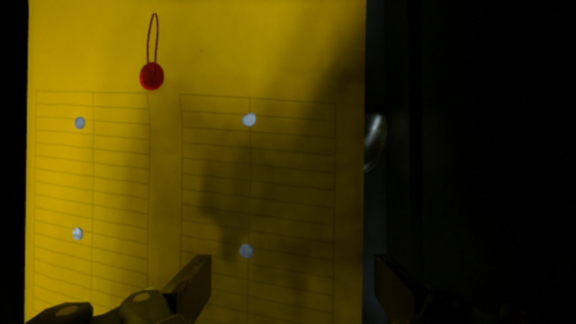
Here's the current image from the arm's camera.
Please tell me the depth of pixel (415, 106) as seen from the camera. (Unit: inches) Looks like 6.7 inches.
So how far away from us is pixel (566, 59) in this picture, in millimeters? That's 73 millimeters.
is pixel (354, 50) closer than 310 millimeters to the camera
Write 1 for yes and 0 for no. 1
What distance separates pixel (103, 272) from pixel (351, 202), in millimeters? Just about 167 millimeters.
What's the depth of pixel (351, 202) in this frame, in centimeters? Pixel (351, 202) sits about 12.6 centimeters away.
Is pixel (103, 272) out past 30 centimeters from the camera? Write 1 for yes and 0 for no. 0
